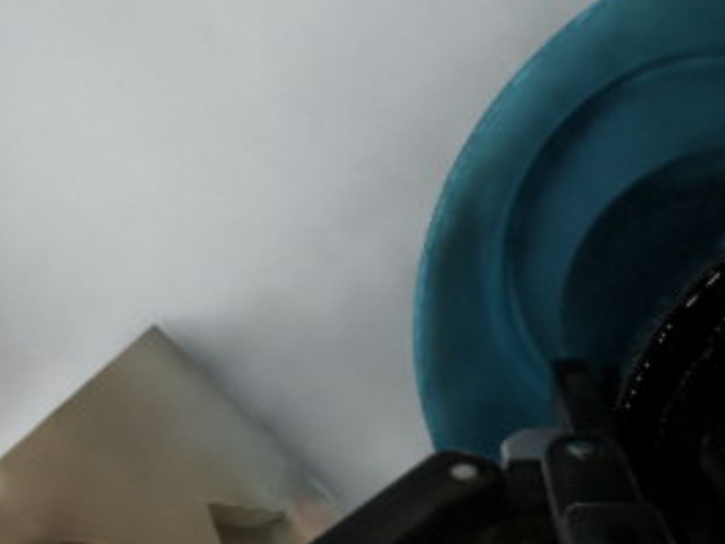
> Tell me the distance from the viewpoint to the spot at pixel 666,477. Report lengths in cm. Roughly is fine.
roughly 14 centimeters
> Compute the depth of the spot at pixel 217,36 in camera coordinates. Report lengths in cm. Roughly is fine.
roughly 25 centimeters
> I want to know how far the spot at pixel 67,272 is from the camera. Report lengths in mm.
roughly 269 millimeters
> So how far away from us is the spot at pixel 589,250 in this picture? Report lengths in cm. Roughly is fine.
roughly 20 centimeters
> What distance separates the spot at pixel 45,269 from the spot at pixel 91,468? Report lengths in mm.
roughly 91 millimeters
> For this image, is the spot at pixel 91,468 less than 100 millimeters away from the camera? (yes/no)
no
